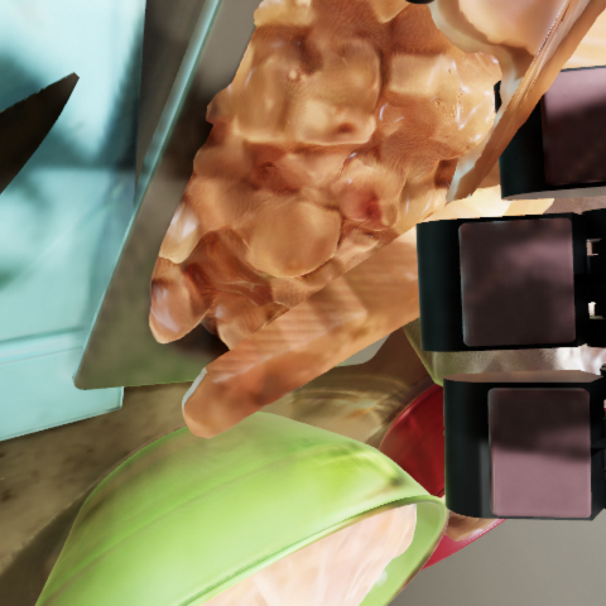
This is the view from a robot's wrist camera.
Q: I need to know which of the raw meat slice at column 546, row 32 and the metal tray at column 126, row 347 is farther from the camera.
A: the metal tray
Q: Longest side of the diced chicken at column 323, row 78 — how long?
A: approximately 35 mm
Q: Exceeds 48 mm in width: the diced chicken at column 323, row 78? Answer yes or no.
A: no
